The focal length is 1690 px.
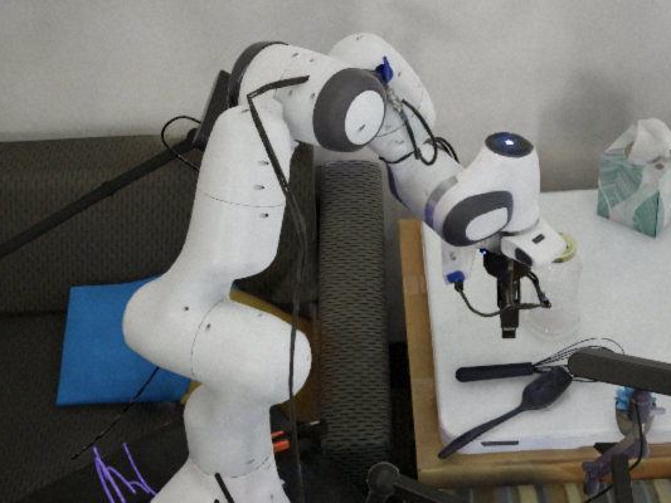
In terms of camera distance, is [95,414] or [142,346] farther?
[95,414]

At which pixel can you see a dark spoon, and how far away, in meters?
[541,395], 2.632 meters

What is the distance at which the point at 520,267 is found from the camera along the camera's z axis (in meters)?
2.483

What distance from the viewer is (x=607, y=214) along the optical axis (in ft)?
9.702

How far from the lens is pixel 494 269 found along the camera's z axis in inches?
98.18

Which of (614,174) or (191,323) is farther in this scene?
(614,174)

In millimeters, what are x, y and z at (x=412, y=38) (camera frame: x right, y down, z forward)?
(140, -389, 3070)

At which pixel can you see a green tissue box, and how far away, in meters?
(636, 185), 2.875 meters

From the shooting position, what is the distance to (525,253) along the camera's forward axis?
242.0 centimetres

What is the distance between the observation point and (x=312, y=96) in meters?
2.018

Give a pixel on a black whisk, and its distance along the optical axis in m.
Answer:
[492,374], 2.653 m

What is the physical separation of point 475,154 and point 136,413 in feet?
2.699

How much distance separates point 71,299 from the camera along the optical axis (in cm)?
307.3

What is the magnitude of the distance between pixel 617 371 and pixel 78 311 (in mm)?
1359

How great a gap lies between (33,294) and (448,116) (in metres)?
0.847

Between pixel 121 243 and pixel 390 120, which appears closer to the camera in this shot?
pixel 390 120

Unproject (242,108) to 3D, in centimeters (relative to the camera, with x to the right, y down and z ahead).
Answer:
(-11.2, -17.1, 202.2)

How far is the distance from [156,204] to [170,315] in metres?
0.992

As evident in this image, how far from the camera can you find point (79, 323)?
3.034 metres

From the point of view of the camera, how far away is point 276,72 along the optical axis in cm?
205.4
